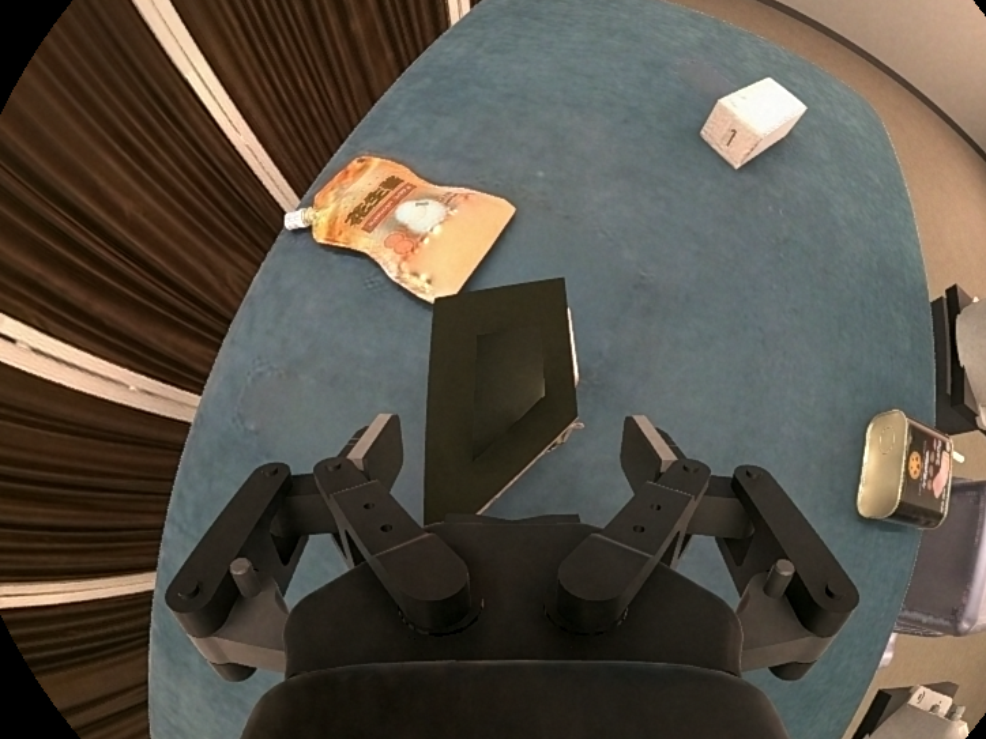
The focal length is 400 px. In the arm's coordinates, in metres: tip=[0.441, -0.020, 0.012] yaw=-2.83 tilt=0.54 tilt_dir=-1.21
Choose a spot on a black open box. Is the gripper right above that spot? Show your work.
Black open box: at (499, 406)
Spot straight below the gripper: (512, 436)
Offset right in the image ≈ -0.006 m
Offset up in the image ≈ 0.014 m
Image right, in the arm's axes = (cos(yaw), sin(yaw)) = (cos(-2.83), sin(-2.83)) = (-0.952, -0.307)
Image up, in the arm's axes = (-sin(yaw), cos(yaw)) = (0.307, -0.952)
Move = offset right · image right + offset up · image up = -0.006 · (-0.952, -0.307) + 0.014 · (0.307, -0.952) = (0.010, -0.011) m
New position = tip + move = (0.441, -0.020) + (0.010, -0.011) = (0.451, -0.031) m
Length of the move = √(0.010² + (-0.011)²) = 0.015 m
Lined up (within 0.02 m)? 0.015 < 0.02, so yes
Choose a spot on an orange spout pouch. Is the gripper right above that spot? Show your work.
Orange spout pouch: at (452, 236)
Spot straight below the gripper: (512, 436)
Offset right in the image ≈ -0.049 m
Offset up in the image ≈ 0.152 m
Image right, in the arm's axes = (cos(yaw), sin(yaw)) = (cos(-2.83), sin(-2.83)) = (-0.952, -0.307)
Image up, in the arm's axes = (-sin(yaw), cos(yaw)) = (0.307, -0.952)
Move = offset right · image right + offset up · image up = -0.049 · (-0.952, -0.307) + 0.152 · (0.307, -0.952) = (0.093, -0.130) m
New position = tip + move = (0.441, -0.020) + (0.093, -0.130) = (0.534, -0.150) m
Length of the move = √(0.093² + (-0.130)²) = 0.160 m
Lined up (within 0.02 m)? 0.160 ≥ 0.02, so no
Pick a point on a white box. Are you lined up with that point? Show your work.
White box: at (725, 131)
Spot straight below the gripper: (512, 436)
Offset right in the image ≈ 0.209 m
Offset up in the image ≈ 0.298 m
Image right, in the arm's axes = (cos(yaw), sin(yaw)) = (cos(-2.83), sin(-2.83)) = (-0.952, -0.307)
Image up, in the arm's axes = (-sin(yaw), cos(yaw)) = (0.307, -0.952)
Move = offset right · image right + offset up · image up = 0.209 · (-0.952, -0.307) + 0.298 · (0.307, -0.952) = (-0.107, -0.348) m
New position = tip + move = (0.441, -0.020) + (-0.107, -0.348) = (0.334, -0.368) m
Length of the move = √((-0.107)² + (-0.348)²) = 0.364 m
Lined up (within 0.02 m)? 0.364 ≥ 0.02, so no
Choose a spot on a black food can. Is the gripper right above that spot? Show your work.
Black food can: at (904, 460)
Spot straight below the gripper: (512, 436)
Offset right in the image ≈ 0.315 m
Offset up in the image ≈ -0.033 m
Image right, in the arm's axes = (cos(yaw), sin(yaw)) = (cos(-2.83), sin(-2.83)) = (-0.952, -0.307)
Image up, in the arm's axes = (-sin(yaw), cos(yaw)) = (0.307, -0.952)
Move = offset right · image right + offset up · image up = 0.315 · (-0.952, -0.307) + (-0.033) · (0.307, -0.952) = (-0.310, -0.065) m
New position = tip + move = (0.441, -0.020) + (-0.310, -0.065) = (0.131, -0.085) m
Length of the move = √((-0.310)² + (-0.065)²) = 0.317 m
Lined up (within 0.02 m)? 0.317 ≥ 0.02, so no
